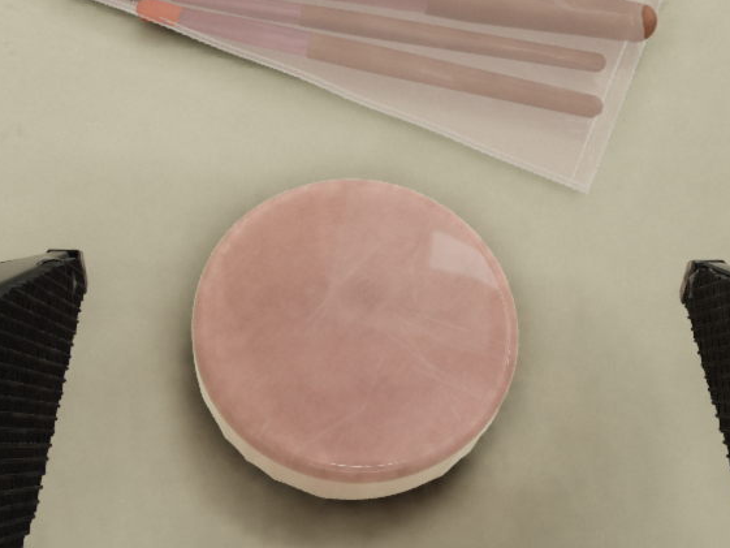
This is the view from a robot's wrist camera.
Measured from the camera, the round pink disc near (392, 332) is 13.7 cm away.
Pixel (402, 240) appears at a camera distance of 14.5 cm.
The image puts pixel (17, 254) at a depth of 15.6 cm.
Of pixel (665, 318) and pixel (309, 313), the camera is closer to pixel (309, 313).
As the crow flies, the round pink disc near (392, 332) to pixel (309, 313) is 1.4 cm.
The distance between the lens and pixel (691, 172) is 17.6 cm.
In camera coordinates, pixel (506, 322) has a depth of 14.0 cm.
